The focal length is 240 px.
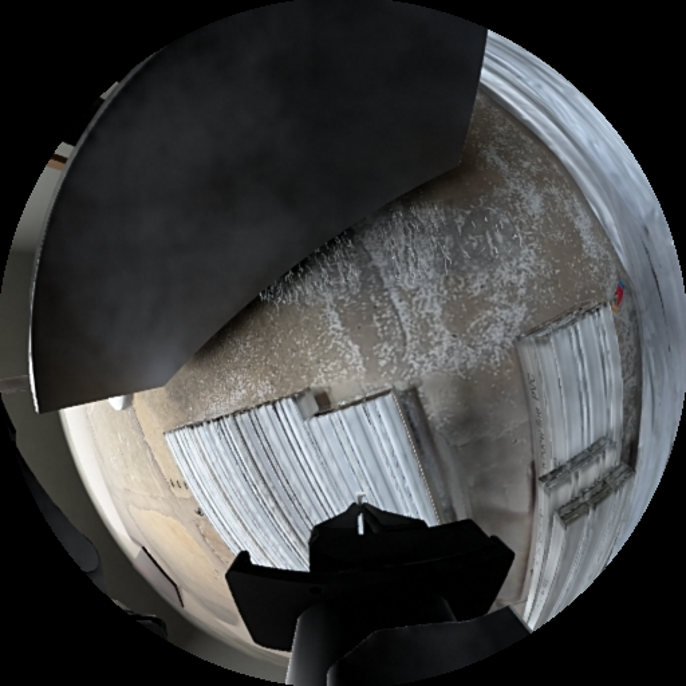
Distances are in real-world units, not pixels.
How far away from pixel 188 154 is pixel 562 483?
1.171 ft

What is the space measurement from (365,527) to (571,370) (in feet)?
0.724

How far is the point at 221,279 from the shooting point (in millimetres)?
173

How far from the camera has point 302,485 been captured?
234 millimetres

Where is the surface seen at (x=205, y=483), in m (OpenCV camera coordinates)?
(-0.206, 0.210, 0.273)

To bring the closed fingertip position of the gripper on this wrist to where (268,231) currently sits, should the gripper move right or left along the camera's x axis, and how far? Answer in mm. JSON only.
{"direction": "left", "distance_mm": 66}

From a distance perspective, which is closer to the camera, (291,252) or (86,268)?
(86,268)

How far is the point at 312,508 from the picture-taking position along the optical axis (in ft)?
0.762

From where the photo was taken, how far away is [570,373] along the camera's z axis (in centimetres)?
14.9

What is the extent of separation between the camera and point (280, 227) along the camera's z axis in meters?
0.158

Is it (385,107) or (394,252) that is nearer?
(385,107)

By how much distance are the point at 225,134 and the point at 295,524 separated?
368mm

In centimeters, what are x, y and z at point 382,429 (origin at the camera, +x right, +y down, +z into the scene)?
(3.6, 7.8, 20.5)

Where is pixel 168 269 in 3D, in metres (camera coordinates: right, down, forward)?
(-0.115, -0.048, 0.122)

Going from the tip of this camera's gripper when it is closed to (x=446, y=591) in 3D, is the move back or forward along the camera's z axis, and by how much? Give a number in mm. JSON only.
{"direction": "back", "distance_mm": 98}

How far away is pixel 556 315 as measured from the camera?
0.640ft

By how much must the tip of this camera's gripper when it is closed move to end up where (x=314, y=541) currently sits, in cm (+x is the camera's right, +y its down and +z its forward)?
(-2.3, -4.4, -7.4)

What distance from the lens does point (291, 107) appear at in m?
0.070

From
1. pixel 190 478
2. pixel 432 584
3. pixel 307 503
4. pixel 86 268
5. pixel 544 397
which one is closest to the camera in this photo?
pixel 432 584

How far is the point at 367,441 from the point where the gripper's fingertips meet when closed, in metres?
0.077

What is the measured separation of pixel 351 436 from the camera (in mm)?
216

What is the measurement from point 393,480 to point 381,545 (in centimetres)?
15.4

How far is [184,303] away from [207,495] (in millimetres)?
308

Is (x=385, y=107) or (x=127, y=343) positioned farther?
(x=127, y=343)

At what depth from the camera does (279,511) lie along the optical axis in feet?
0.788

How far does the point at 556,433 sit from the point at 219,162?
341 mm

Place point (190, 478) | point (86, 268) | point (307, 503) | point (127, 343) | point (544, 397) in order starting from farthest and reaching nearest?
point (190, 478) → point (307, 503) → point (544, 397) → point (127, 343) → point (86, 268)
